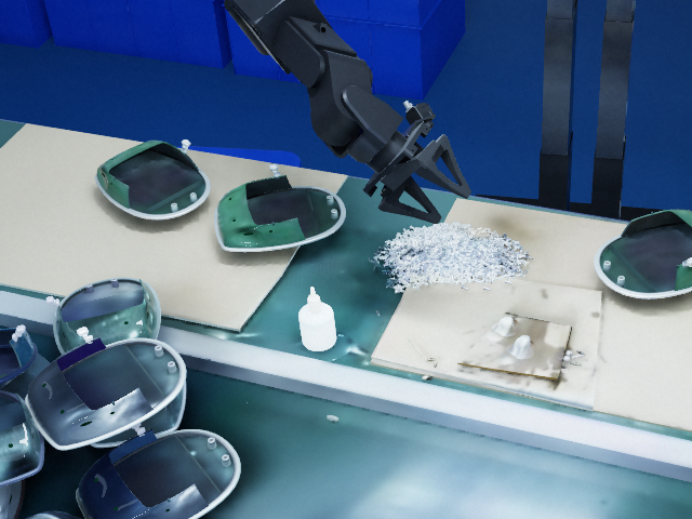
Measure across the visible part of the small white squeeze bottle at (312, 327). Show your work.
Actual size ≈ 4.5 cm
Endpoints: (300, 329), (335, 325)
Size in pixels = √((335 − 300)² + (329 − 325)²) = 35 px
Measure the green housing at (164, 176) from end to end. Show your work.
Actual size ≈ 14.1 cm
Endpoints: (113, 203), (194, 162)
Size in pixels = √((194 − 113)² + (203 − 162)²) = 91 px
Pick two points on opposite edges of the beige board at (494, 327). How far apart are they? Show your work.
Actual size ≈ 27.1 cm
Endpoints: (398, 305), (596, 351)
Size in pixels = √((596 − 398)² + (351 − 305)²) = 203 px
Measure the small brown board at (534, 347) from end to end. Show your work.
Actual size ≈ 10.9 cm
Endpoints: (481, 338), (565, 353)
Size in pixels = √((565 − 481)² + (353 − 338)²) = 85 px
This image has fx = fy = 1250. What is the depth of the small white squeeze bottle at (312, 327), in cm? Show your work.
Depth = focal length × actual size ÷ size in pixels = 1250 × 4.5 ÷ 35 = 160.7 cm
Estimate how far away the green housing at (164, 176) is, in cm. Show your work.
Depth = focal length × actual size ÷ size in pixels = 1250 × 14.1 ÷ 91 = 193.7 cm
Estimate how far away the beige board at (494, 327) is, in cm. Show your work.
Depth = focal length × actual size ÷ size in pixels = 1250 × 27.1 ÷ 203 = 166.9 cm
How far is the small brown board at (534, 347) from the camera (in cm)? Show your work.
Depth = focal length × actual size ÷ size in pixels = 1250 × 10.9 ÷ 85 = 160.3 cm
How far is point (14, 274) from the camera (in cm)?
179.8
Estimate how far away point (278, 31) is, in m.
1.650
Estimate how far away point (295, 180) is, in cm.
192.9
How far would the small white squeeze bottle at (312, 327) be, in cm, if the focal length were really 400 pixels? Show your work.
Depth = focal length × actual size ÷ size in pixels = 400 × 4.5 ÷ 35 = 51.4 cm
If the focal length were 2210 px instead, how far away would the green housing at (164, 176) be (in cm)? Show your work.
Depth = focal length × actual size ÷ size in pixels = 2210 × 14.1 ÷ 91 = 342.4 cm
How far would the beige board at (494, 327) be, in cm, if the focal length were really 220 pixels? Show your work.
Depth = focal length × actual size ÷ size in pixels = 220 × 27.1 ÷ 203 = 29.4 cm
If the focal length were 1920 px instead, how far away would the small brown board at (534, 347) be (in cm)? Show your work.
Depth = focal length × actual size ÷ size in pixels = 1920 × 10.9 ÷ 85 = 246.2 cm
